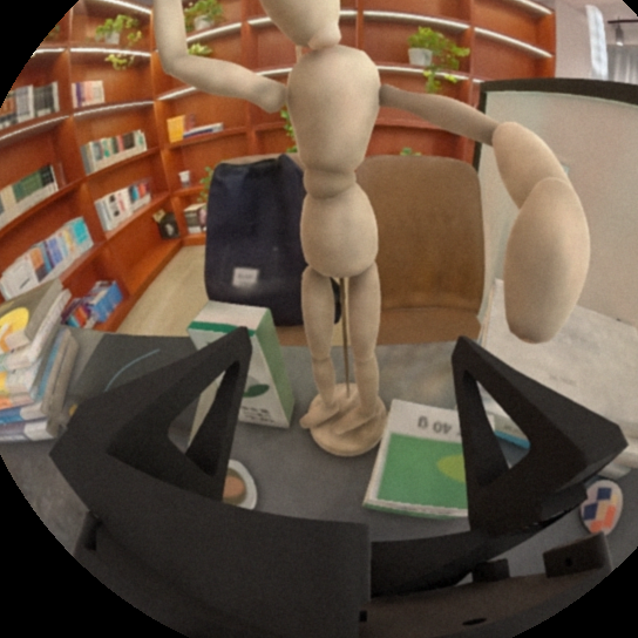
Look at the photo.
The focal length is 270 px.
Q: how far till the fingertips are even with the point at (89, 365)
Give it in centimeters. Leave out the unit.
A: 4.7
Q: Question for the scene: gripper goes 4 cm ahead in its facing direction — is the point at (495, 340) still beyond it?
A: yes
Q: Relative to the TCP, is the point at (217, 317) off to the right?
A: no
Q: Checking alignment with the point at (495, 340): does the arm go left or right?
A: right
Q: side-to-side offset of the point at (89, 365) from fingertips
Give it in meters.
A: left by 0.354
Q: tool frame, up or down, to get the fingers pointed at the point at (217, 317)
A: down
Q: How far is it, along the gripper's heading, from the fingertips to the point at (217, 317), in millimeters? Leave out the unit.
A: 51
